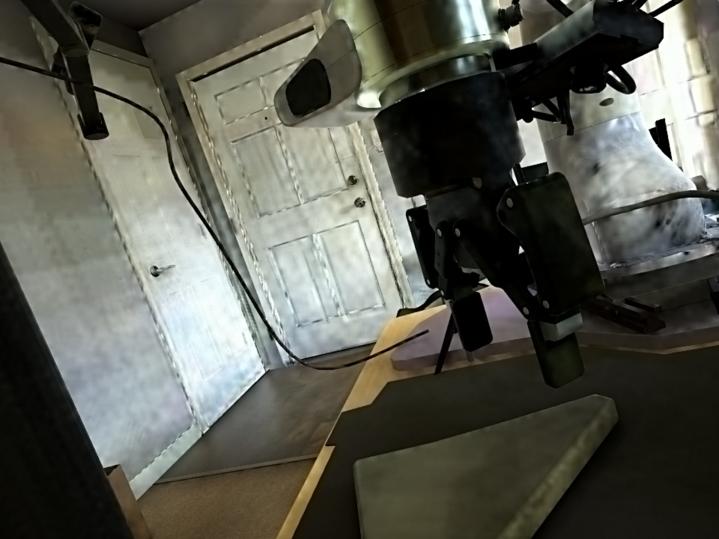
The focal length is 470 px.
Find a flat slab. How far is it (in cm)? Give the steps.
Pixel: (526, 486)
Opposite edges: (359, 523), (589, 459)
Size in the image = √((589 − 359)² + (523 − 459)²) = 239 px
Physical size ≈ 13.7 cm
Depth = focal length × physical size ÷ size in the image = 470 × 13.7 ÷ 239 = 26.9 cm
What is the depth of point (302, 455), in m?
2.00
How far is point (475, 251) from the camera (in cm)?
24.3
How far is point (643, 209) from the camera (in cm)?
43.5
